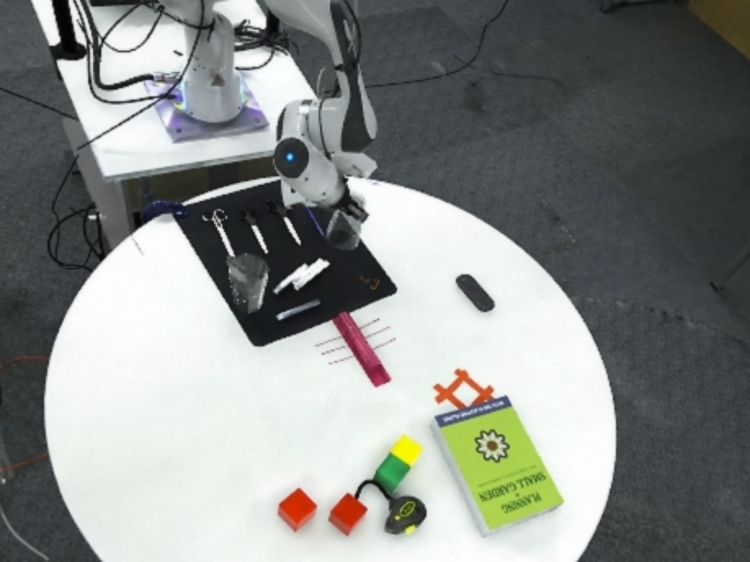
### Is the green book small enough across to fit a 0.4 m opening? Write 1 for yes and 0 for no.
1

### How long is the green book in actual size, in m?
I make the green book about 0.26 m.

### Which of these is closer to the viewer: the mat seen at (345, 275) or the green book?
I'd say the green book.

